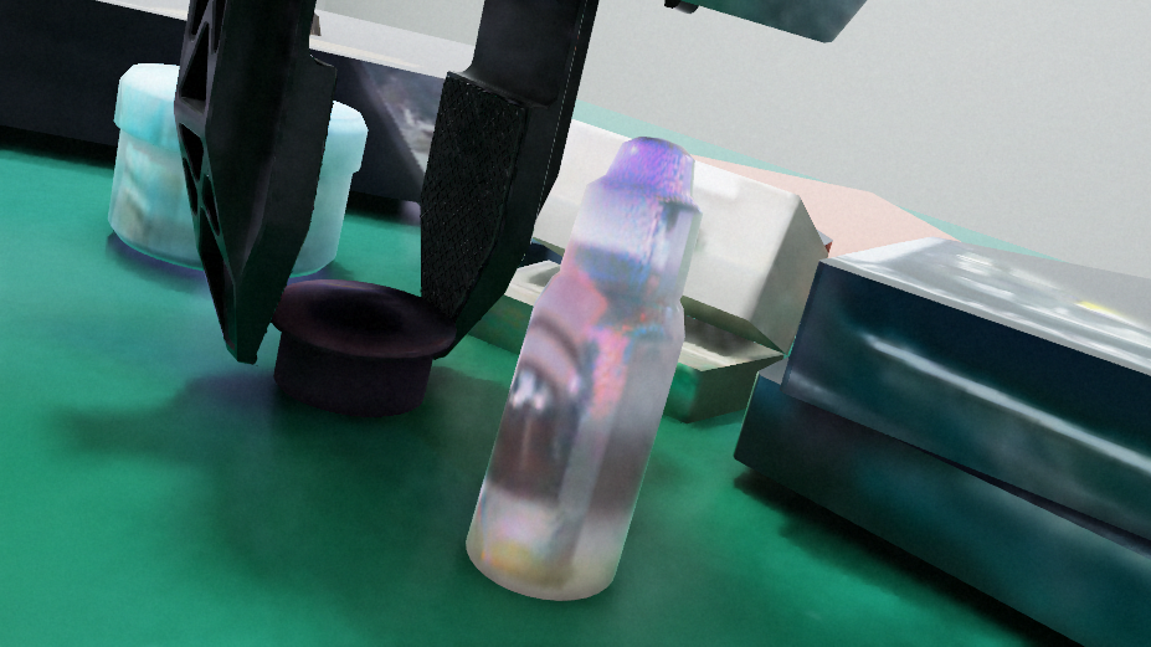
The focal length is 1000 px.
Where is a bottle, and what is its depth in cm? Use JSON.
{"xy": [550, 547], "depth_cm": 13.2}
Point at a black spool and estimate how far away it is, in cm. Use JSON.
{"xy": [358, 373], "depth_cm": 16.8}
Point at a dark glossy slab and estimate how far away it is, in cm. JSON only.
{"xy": [980, 364], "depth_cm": 15.3}
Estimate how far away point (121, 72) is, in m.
0.27
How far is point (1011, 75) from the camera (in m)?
1.34
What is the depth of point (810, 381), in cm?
16.5
